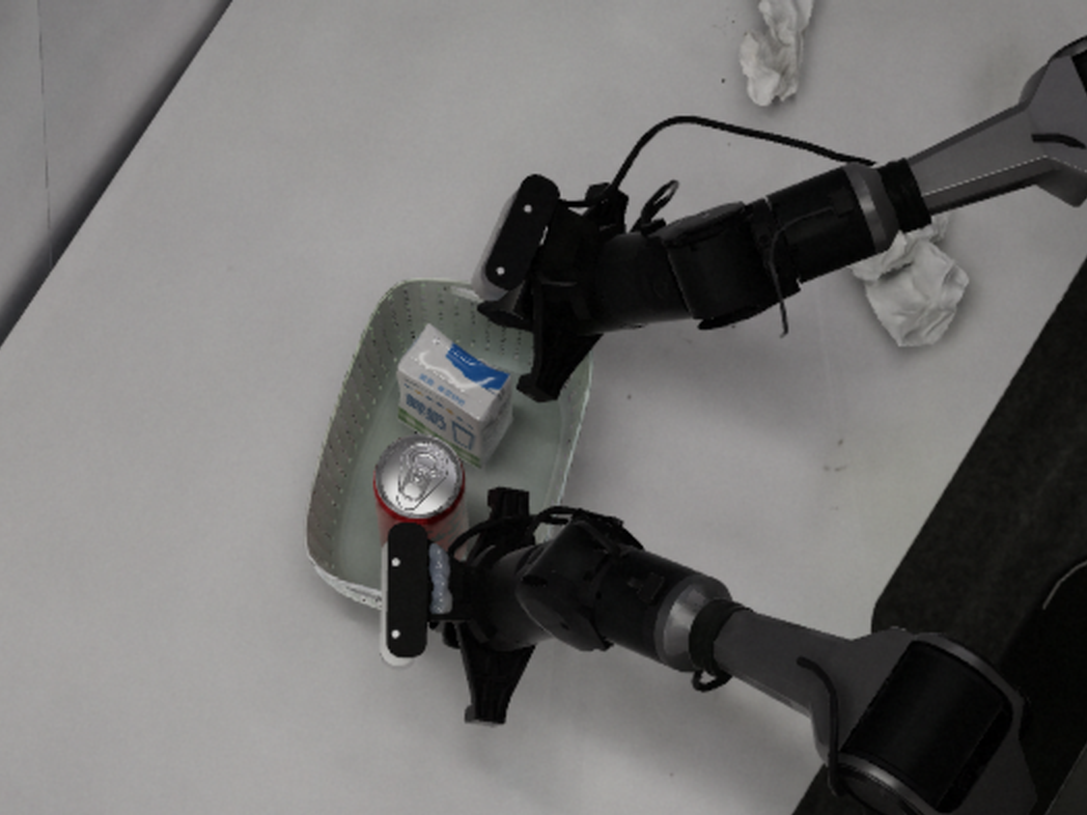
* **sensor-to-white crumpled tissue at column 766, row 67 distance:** 3.5 metres
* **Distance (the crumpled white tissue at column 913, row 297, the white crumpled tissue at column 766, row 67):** 0.2 metres
